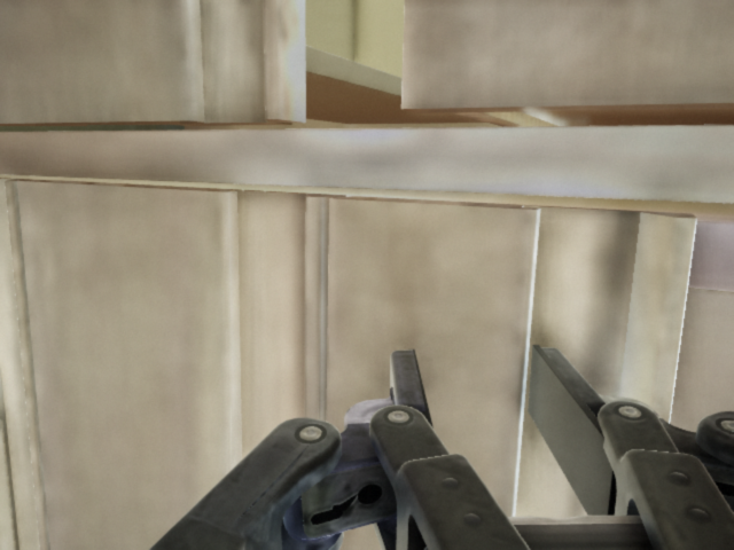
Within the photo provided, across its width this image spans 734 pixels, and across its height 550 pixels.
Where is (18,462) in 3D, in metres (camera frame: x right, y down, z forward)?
(-0.183, 0.099, 0.303)

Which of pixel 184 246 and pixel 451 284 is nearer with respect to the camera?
pixel 451 284

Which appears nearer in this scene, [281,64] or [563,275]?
[563,275]

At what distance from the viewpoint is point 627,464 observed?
99 mm

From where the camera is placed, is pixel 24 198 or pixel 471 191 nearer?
pixel 471 191

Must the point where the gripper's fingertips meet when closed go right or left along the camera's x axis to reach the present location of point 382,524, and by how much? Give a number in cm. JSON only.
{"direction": "left", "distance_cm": 2.8}

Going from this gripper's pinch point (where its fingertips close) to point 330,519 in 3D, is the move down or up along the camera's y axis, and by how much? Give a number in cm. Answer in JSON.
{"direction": "down", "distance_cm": 1.9}

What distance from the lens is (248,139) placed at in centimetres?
20.0

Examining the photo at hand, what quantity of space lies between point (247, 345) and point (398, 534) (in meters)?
0.133

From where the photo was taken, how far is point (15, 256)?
0.254m

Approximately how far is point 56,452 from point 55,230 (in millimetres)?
104

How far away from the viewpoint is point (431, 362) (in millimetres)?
175

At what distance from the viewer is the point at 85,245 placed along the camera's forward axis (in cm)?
23.4

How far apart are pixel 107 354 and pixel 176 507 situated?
0.069 metres

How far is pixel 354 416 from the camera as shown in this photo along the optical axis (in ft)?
0.436

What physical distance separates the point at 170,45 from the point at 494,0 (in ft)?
0.387

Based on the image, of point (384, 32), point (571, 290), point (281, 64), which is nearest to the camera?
point (571, 290)

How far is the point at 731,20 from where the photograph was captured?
141mm

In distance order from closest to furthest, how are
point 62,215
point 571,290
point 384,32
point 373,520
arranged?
point 373,520, point 571,290, point 62,215, point 384,32

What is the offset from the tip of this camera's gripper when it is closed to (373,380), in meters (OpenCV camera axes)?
(-0.029, 0.004, 0.016)

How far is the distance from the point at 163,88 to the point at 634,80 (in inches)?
6.33

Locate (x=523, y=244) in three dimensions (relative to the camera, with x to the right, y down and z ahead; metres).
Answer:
(0.043, -0.008, 0.158)

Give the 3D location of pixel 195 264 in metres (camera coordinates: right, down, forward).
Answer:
(-0.063, -0.004, 0.210)

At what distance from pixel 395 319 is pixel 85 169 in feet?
0.488

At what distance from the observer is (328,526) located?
0.116 metres

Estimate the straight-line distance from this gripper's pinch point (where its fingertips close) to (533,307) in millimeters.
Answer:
29

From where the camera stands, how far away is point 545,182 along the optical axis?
16.0 centimetres
